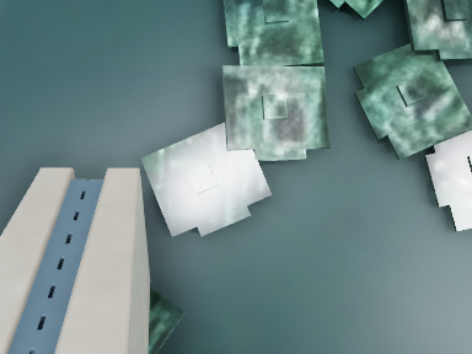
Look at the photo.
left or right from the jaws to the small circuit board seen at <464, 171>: Right.
